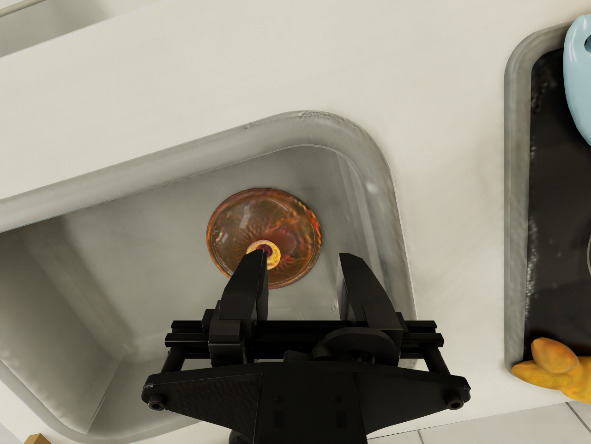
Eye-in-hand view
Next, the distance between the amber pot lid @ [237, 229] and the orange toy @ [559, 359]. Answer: About 20cm
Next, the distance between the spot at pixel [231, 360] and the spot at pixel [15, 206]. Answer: About 12cm
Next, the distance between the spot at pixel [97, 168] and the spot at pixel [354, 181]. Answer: About 13cm
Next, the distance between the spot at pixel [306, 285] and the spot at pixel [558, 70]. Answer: About 19cm
